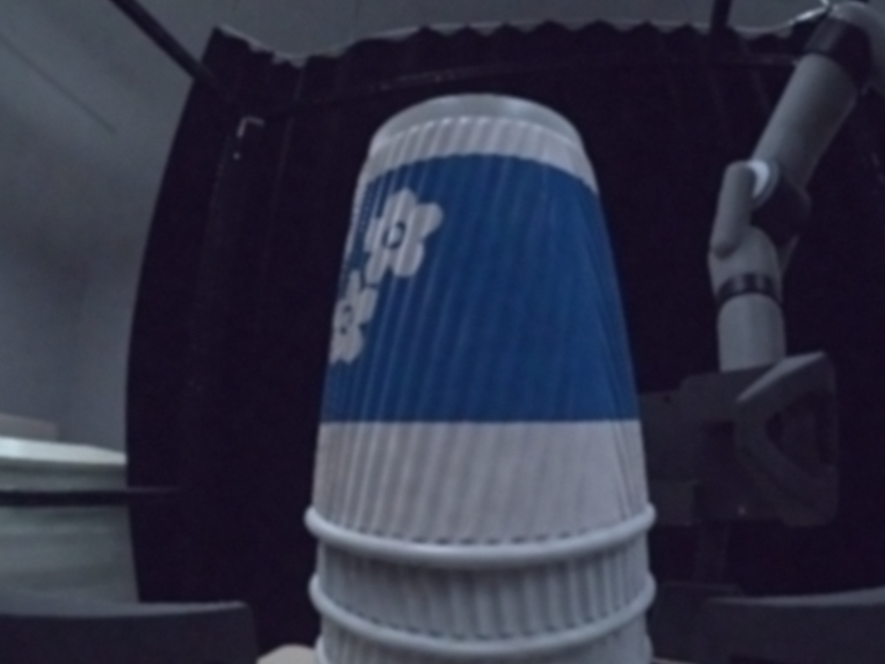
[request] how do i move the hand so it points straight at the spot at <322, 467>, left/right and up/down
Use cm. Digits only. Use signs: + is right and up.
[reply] [-3.1, 3.5]
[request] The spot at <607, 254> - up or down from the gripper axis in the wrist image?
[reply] up
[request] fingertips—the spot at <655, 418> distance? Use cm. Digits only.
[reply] 18.7
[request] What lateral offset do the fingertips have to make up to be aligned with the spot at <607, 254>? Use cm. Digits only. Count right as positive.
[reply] 2.9
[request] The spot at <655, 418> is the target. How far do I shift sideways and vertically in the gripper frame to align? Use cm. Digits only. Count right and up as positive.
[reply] [9.5, 2.8]
